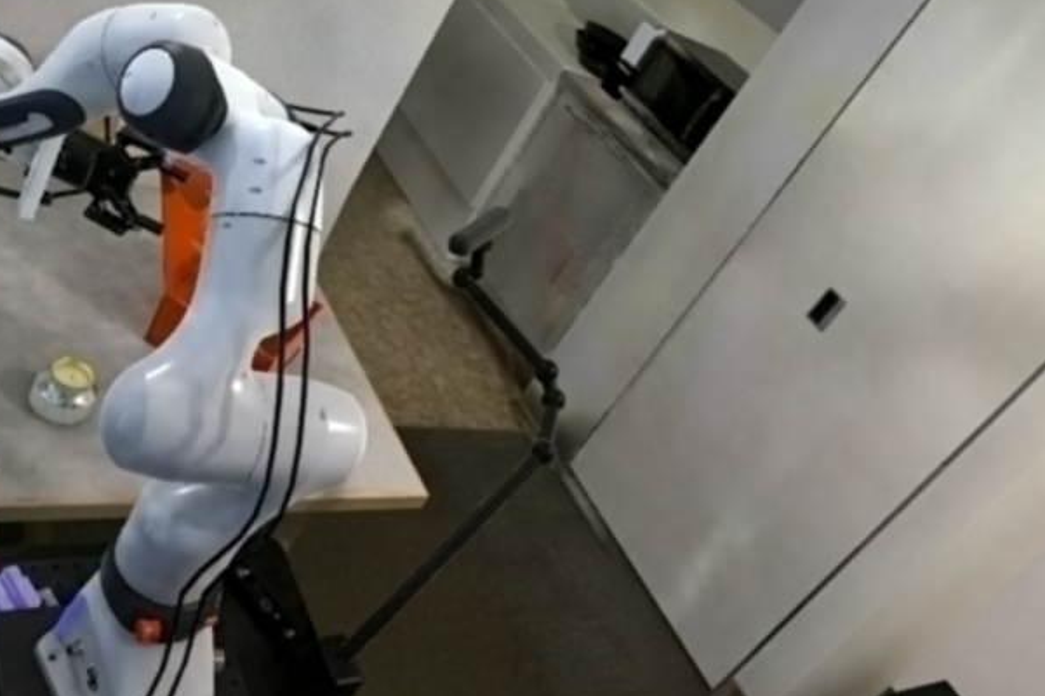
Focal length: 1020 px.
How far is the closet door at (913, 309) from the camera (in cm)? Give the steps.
Real size ≈ 78.0 cm
Endpoints: (773, 200), (1016, 389)
Apparent size = √((1016 − 773)² + (389 − 200)²) = 308 px
Distance from the camera = focal length × real size / apparent size = 1020 × 78.0 / 308 = 258.3 cm
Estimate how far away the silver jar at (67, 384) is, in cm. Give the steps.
Real size ≈ 9.1 cm
Endpoints: (49, 422), (80, 360)
Apparent size = √((80 − 49)² + (422 − 360)²) = 69 px
Distance from the camera = focal length × real size / apparent size = 1020 × 9.1 / 69 = 134.5 cm
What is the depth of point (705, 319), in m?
2.927
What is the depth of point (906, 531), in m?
2.393
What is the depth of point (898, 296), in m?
2.487
